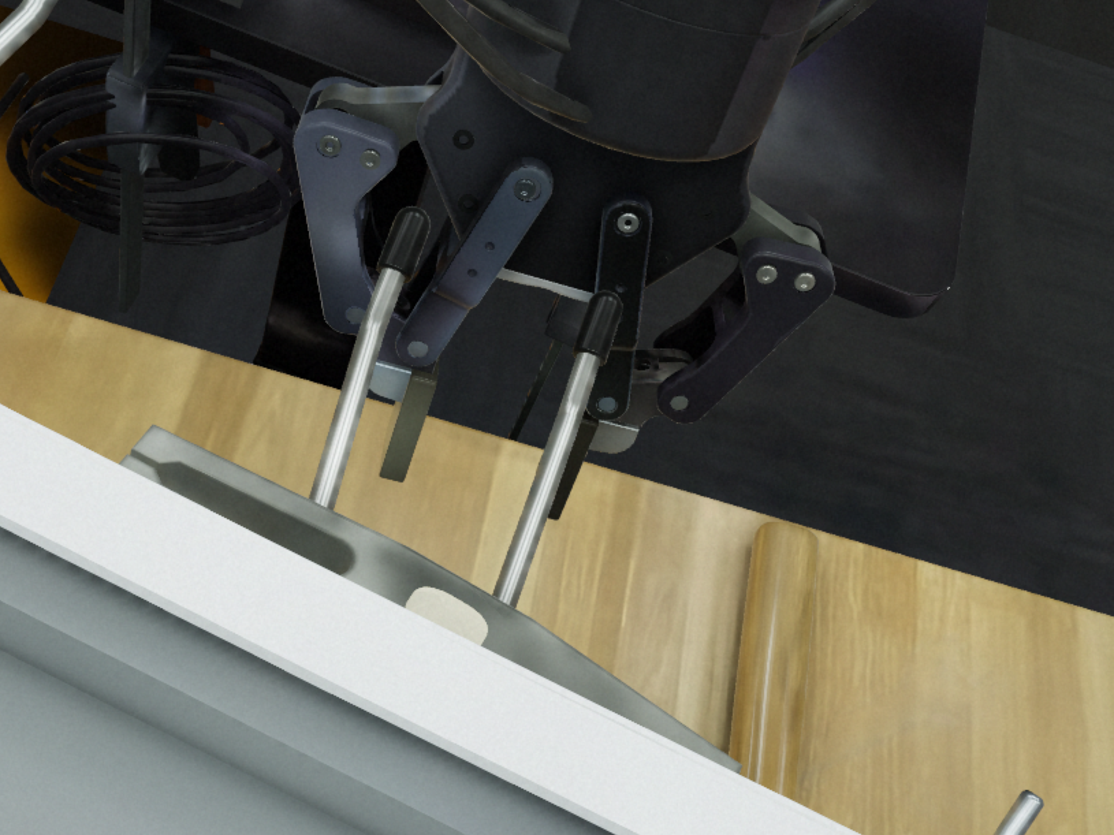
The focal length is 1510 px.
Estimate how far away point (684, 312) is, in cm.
174.0
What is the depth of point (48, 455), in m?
0.154
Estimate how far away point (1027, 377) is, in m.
1.833
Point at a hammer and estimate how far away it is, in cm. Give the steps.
Location: (755, 719)
Edge pixels: (739, 657), (808, 664)
Span in pixels = √((808 - 739)² + (664 - 657)²) = 69 px
Actual span ≈ 2.9 cm
Depth = focal length × actual span / span in pixels = 1510 × 2.9 / 69 = 63.5 cm
